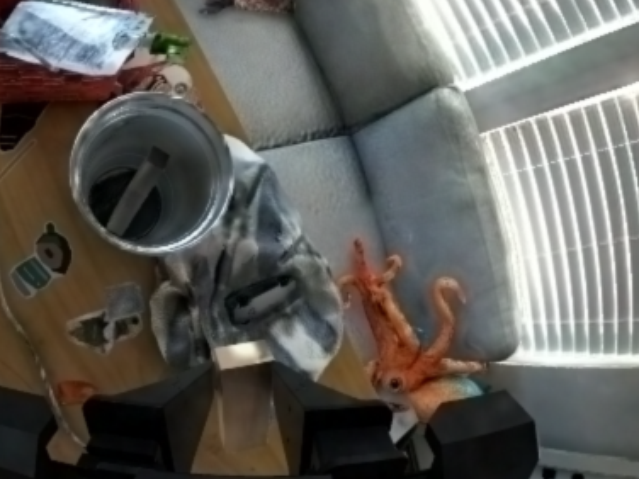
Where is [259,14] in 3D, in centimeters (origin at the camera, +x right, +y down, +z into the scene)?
(-17.4, -72.6, 104.9)

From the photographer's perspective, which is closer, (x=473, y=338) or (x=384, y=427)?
(x=384, y=427)

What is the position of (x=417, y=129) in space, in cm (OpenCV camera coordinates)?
(30.1, -32.3, 107.7)

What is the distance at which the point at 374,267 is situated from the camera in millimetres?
1209

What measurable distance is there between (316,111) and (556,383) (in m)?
1.305

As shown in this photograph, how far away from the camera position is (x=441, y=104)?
1.014 meters

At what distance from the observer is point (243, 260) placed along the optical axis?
0.286 meters

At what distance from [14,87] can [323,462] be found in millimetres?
309

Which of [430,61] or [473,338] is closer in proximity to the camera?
[430,61]

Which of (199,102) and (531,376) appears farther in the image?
(531,376)

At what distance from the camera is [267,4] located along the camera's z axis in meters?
1.034

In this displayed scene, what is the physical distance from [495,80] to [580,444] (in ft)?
4.576

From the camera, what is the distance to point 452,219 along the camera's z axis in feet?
3.567

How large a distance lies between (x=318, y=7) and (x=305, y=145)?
483 millimetres

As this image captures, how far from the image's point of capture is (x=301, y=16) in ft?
3.672

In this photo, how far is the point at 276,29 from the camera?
3.554 feet

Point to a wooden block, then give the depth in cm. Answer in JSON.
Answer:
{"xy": [250, 383], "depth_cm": 16.2}

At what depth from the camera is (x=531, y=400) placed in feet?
4.140
